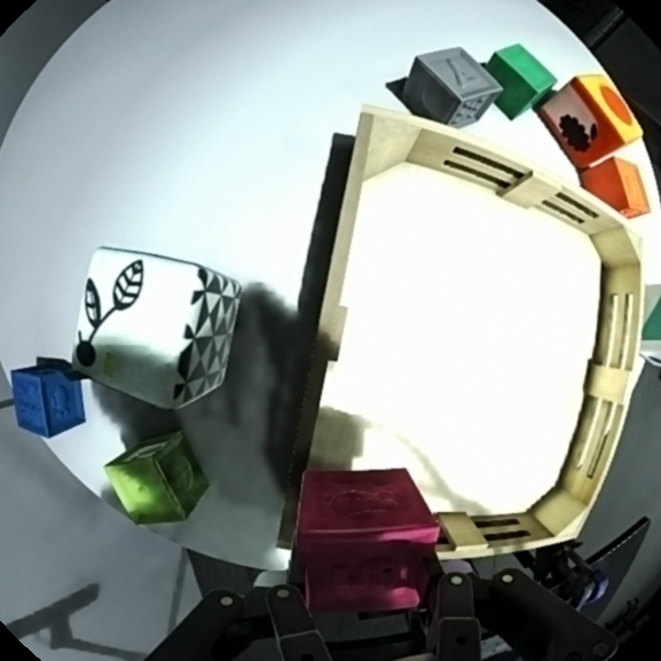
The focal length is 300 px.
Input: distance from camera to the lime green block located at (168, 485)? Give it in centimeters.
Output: About 16.9 centimeters
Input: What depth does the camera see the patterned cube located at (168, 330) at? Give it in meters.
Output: About 0.133 meters
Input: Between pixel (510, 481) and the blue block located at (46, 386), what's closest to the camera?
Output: The blue block located at (46, 386)
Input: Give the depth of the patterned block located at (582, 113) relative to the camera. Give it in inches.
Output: About 6.2 inches
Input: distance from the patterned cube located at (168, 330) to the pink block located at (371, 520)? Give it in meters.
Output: About 0.126 meters
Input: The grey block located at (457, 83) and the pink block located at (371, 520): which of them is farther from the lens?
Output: The grey block
